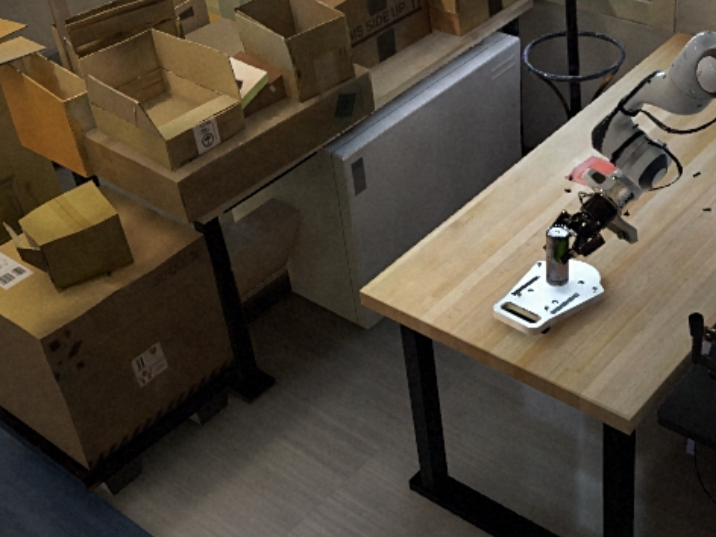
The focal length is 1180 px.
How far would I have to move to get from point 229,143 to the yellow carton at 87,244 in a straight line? 1.5ft
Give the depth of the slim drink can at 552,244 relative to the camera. 8.5ft
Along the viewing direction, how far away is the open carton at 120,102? 10.0ft
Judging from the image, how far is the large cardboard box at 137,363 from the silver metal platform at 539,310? 4.0ft
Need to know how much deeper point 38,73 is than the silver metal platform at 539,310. 2.7ft
